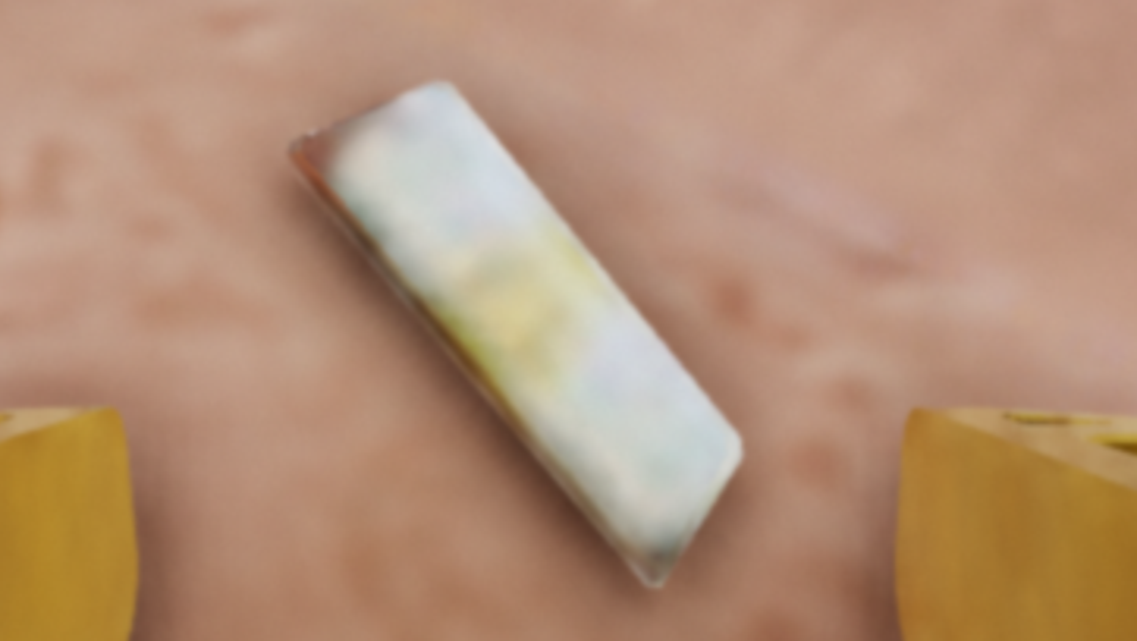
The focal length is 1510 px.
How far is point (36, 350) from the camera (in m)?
0.114
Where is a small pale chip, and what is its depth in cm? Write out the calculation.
Position in the image: (485, 262)
Edges: (359, 113), (703, 517)
Size in the image = √((703 − 359)² + (517 − 113)²) = 531 px
Physical size ≈ 4.0 cm
Distance = focal length × physical size / size in the image = 1510 × 4.0 / 531 = 11.4 cm
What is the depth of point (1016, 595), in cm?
7.3
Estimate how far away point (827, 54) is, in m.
0.126
